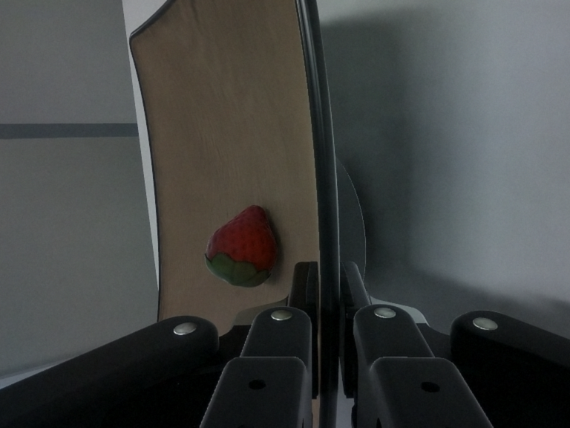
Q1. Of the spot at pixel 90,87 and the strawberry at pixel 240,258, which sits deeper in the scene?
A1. The spot at pixel 90,87

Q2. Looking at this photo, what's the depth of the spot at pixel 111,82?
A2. 103.8 centimeters

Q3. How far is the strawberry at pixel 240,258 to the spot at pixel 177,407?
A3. 11.0 centimeters

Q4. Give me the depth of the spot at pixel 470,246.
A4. 13.5 centimeters

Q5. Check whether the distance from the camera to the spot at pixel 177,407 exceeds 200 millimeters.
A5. Nope

